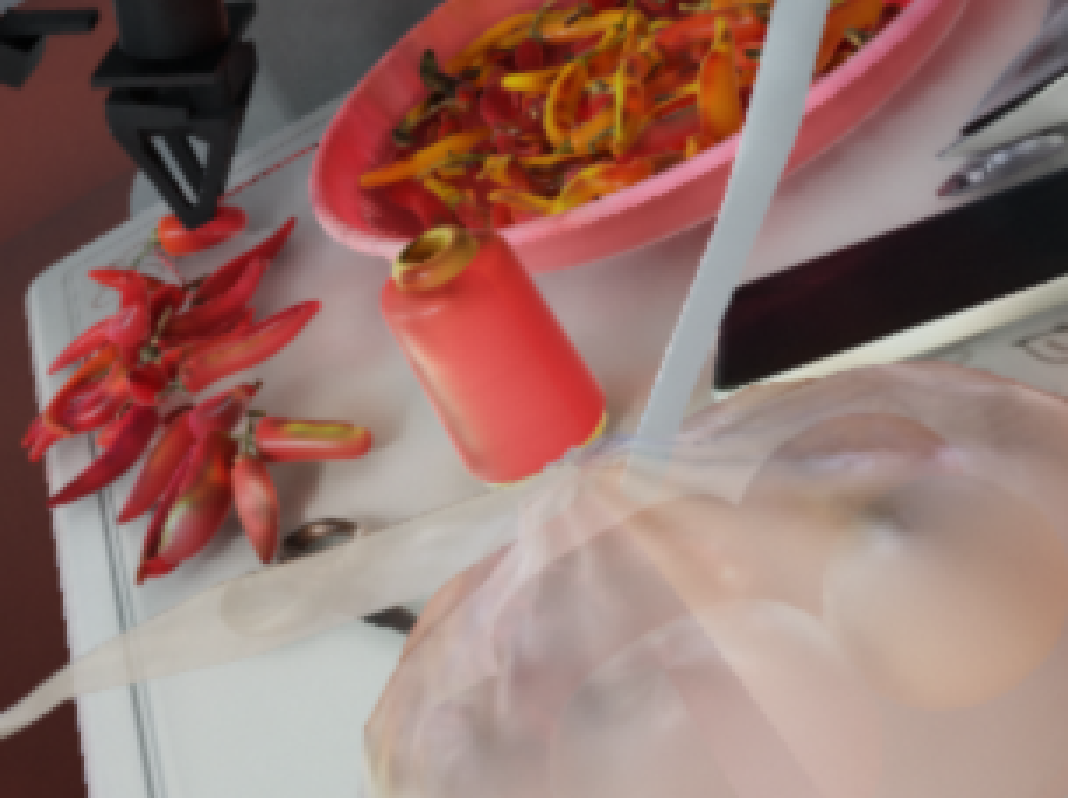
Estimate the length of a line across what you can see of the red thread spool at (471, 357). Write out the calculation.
Real size ≈ 6.0 cm
Edge pixels: (420, 386), (553, 312)
Size in pixels = sqrt((553 - 420)^2 + (386 - 312)^2) = 152 px
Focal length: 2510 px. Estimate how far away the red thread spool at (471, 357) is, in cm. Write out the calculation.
Depth = focal length * real size / size in pixels = 2510 * 6.0 / 152 = 99.1 cm
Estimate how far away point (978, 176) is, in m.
1.00
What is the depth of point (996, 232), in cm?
96.4
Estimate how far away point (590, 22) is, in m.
1.32
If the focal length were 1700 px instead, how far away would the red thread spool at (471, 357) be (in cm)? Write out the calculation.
Depth = focal length * real size / size in pixels = 1700 * 6.0 / 152 = 67.1 cm
